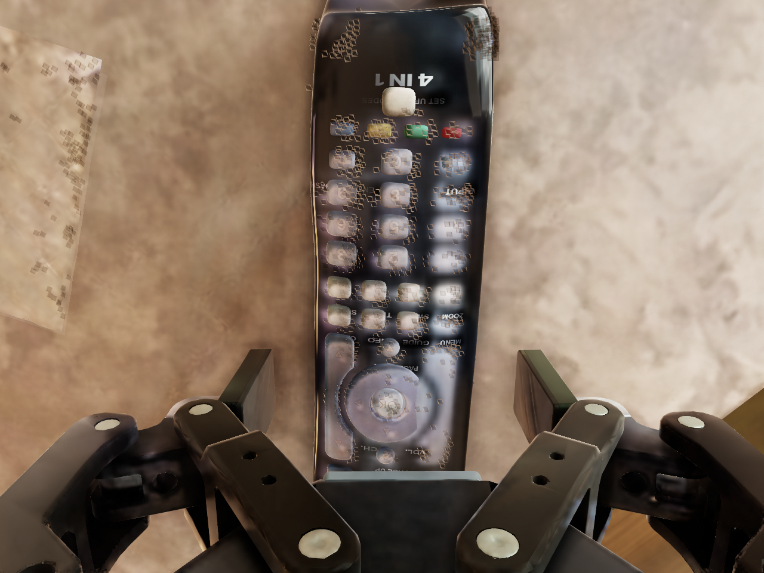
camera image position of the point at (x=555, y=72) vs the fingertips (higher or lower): Higher
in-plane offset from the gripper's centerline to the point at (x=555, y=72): Right by 1.8 inches; up by 3.5 inches
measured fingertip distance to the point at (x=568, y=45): 4.3 inches
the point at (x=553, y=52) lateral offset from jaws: Right by 1.8 inches
